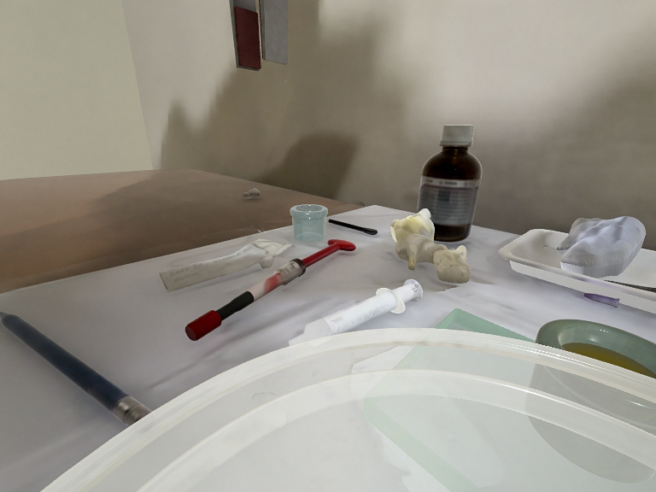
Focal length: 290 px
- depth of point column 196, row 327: 140 mm
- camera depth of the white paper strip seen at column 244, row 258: 227 mm
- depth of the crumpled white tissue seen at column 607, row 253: 198 mm
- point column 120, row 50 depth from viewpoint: 1053 mm
